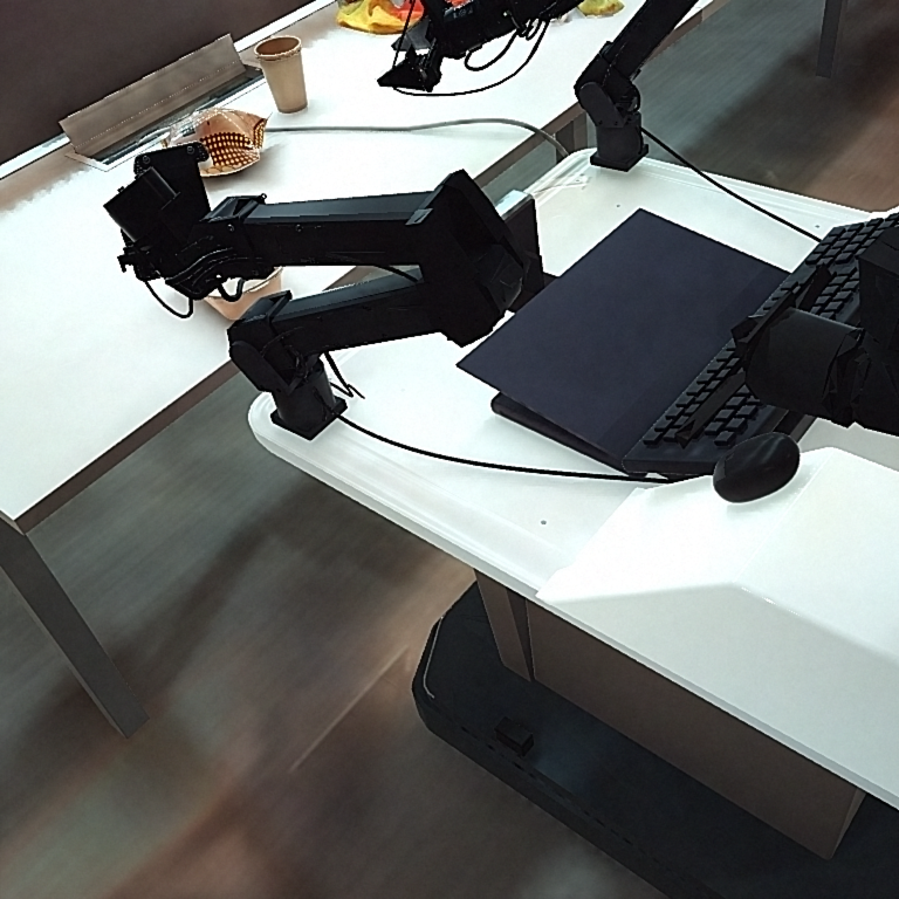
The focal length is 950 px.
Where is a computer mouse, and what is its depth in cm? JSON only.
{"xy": [743, 464], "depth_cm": 70.3}
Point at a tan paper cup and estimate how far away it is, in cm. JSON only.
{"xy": [285, 88], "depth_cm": 154.5}
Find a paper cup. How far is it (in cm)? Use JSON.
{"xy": [279, 48], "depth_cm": 156.3}
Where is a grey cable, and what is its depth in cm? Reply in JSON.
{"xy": [446, 122], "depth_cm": 144.9}
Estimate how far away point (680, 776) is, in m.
1.321
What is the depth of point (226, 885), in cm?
143.1
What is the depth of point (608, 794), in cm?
131.6
